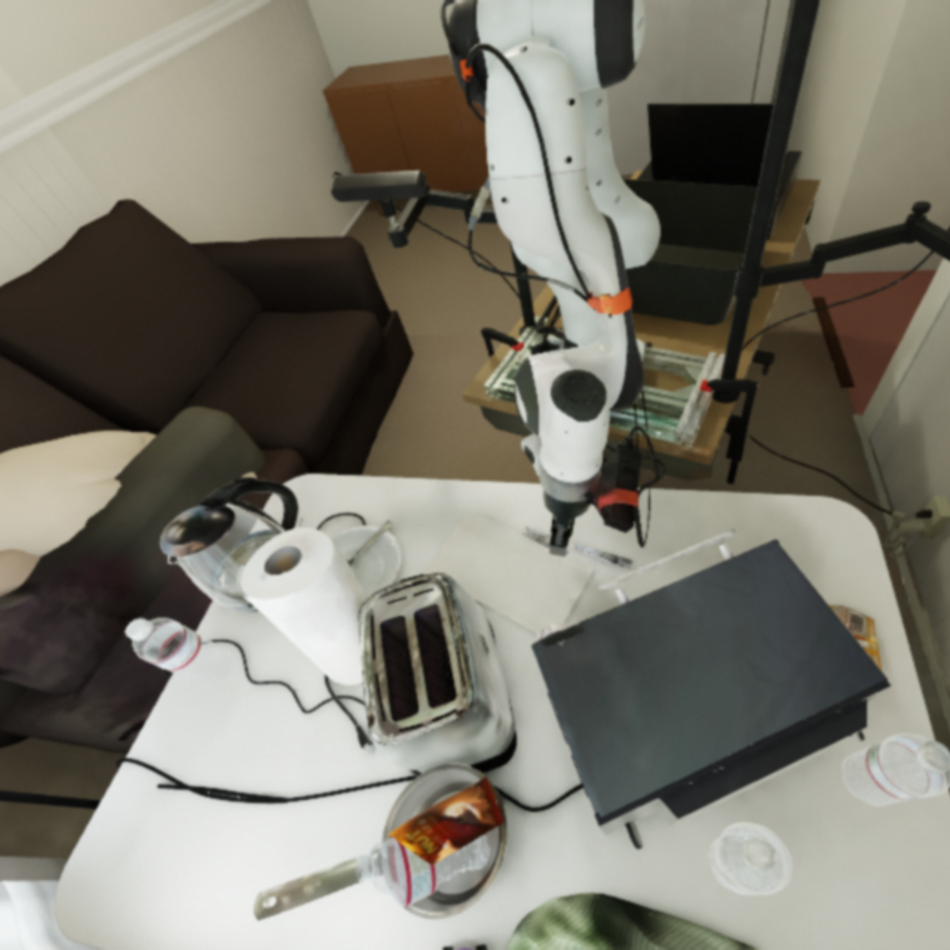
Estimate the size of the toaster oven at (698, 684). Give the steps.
Actual span ~ 35.1 cm
Edge pixels: (570, 748), (838, 616)
Apparent span = sqrt((838 - 570)**2 + (748 - 616)**2) = 299 px
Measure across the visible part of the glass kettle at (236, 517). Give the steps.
Actual span ~ 19.9 cm
Edge pixels: (200, 588), (257, 479)
Apparent span = sqrt((257 - 200)**2 + (588 - 479)**2) = 123 px
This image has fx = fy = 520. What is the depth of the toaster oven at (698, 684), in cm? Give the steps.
Distance = focal length * actual span / apparent span = 520 * 35.1 / 299 = 61.0 cm
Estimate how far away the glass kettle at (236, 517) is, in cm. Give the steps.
Distance = focal length * actual span / apparent span = 520 * 19.9 / 123 = 84.1 cm
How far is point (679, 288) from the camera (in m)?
1.23
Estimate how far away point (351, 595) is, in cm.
72.7
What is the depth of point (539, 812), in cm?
70.9
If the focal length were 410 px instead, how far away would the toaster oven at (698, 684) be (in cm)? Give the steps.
Distance = focal length * actual span / apparent span = 410 * 35.1 / 299 = 48.1 cm
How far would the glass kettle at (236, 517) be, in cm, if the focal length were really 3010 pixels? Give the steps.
Distance = focal length * actual span / apparent span = 3010 * 19.9 / 123 = 487.0 cm
